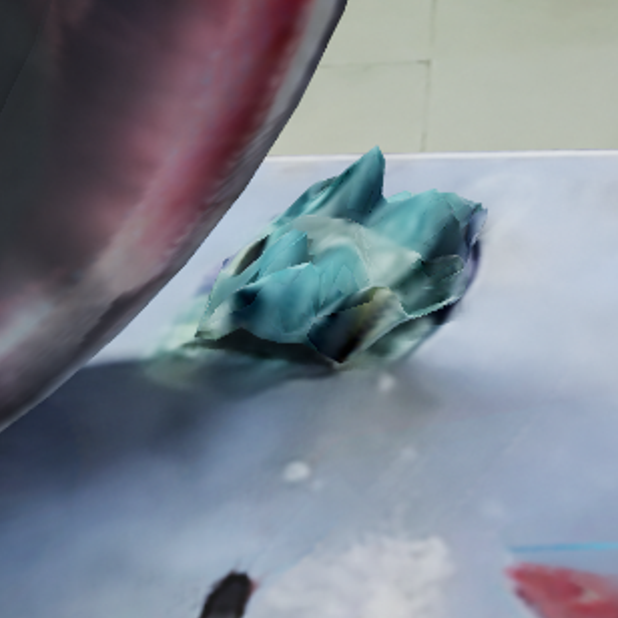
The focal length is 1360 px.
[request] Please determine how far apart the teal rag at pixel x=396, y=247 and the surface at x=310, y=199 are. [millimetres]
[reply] 59 mm.
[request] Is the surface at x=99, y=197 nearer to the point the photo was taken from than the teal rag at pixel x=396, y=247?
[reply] Yes.
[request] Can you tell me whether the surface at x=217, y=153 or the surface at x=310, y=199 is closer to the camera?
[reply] The surface at x=217, y=153.
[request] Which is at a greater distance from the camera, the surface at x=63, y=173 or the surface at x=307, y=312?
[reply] The surface at x=307, y=312.
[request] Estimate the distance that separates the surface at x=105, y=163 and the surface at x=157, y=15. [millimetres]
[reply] 54 mm.
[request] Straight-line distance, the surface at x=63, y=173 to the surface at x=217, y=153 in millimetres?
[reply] 46 mm.
